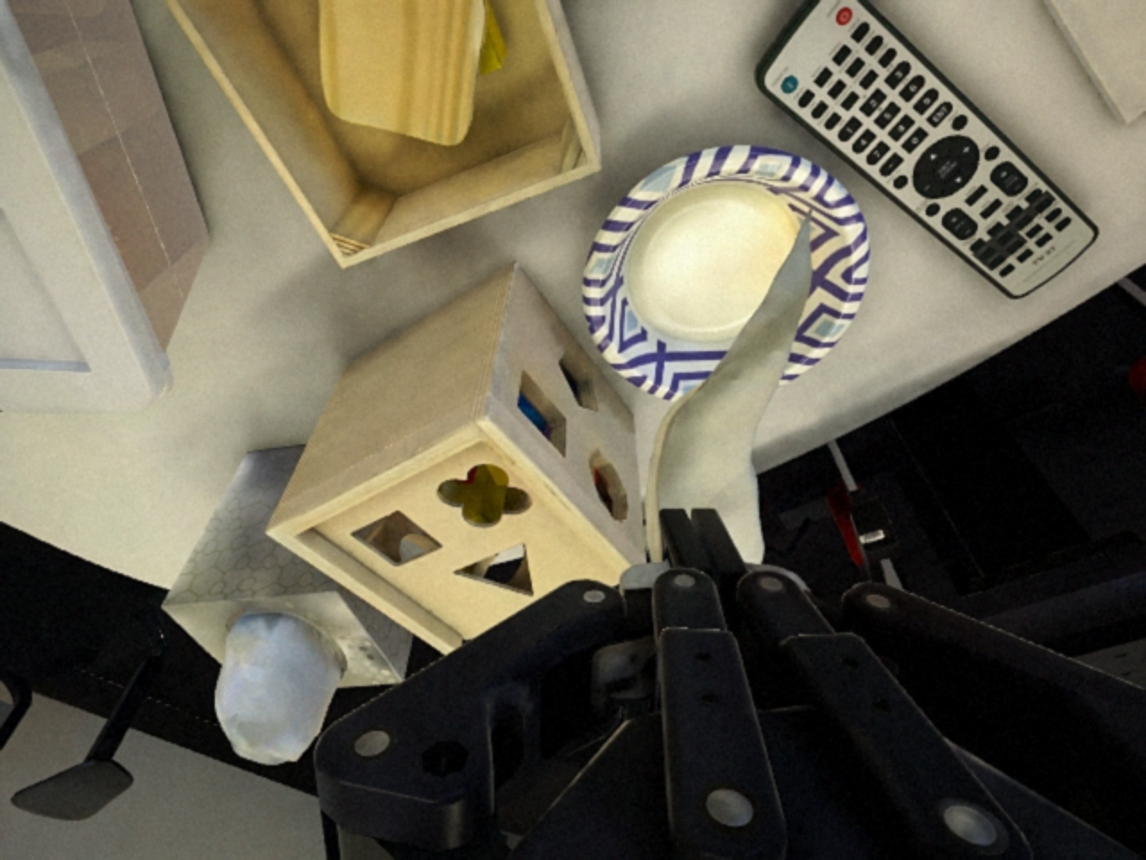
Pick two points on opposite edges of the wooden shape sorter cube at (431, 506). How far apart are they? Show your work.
Actual size ~ 19.9 cm
Edges: (326, 573), (615, 390)
Apparent size = sqrt((615 - 326)**2 + (573 - 390)**2) = 342 px
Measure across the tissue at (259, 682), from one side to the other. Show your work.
Actual size ~ 6.2 cm
Edges: (222, 667), (327, 711)
Apparent size = sqrt((327 - 222)**2 + (711 - 667)**2) = 114 px
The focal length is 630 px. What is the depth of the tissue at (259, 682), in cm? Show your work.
Distance = focal length * actual size / apparent size = 630 * 6.2 / 114 = 34.3 cm
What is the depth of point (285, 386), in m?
0.43
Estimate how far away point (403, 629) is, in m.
0.44
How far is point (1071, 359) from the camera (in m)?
1.31
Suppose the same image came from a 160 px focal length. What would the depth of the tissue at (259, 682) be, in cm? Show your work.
Distance = focal length * actual size / apparent size = 160 * 6.2 / 114 = 8.7 cm
